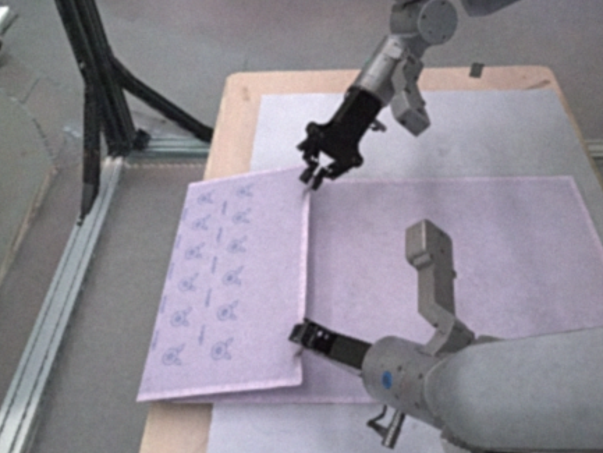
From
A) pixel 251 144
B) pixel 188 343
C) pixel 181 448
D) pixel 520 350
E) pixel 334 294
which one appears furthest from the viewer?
pixel 251 144

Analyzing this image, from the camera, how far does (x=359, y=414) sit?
63.1cm

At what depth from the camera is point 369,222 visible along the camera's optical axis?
0.813m

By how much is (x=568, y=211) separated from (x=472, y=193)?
0.128m

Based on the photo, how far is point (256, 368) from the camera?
2.090ft

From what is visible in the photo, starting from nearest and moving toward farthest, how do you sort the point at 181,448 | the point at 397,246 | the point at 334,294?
the point at 181,448, the point at 334,294, the point at 397,246

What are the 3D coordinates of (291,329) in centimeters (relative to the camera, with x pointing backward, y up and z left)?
(-65.1, -11.2, 1.1)

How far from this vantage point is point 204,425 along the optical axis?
65.2 cm

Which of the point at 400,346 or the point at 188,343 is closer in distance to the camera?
the point at 400,346

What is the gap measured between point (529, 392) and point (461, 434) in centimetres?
4.9

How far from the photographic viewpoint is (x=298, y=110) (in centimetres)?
100.5

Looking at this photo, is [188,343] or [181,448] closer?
[181,448]

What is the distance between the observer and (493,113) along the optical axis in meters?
0.973

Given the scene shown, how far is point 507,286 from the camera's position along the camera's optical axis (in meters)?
0.730

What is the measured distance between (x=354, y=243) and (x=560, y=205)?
0.954 ft

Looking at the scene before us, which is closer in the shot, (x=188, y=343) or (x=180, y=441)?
(x=180, y=441)

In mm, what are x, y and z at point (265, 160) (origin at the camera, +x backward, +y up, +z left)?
(-918, 102, 56)

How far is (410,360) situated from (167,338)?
13.30 inches

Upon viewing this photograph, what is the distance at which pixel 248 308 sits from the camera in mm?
696

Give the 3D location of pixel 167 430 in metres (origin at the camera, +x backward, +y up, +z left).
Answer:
(-0.651, -0.221, 0.145)

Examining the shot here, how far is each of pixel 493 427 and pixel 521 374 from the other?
0.036m

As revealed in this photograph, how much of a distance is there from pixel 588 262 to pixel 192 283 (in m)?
0.496

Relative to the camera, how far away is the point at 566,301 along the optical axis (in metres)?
0.711
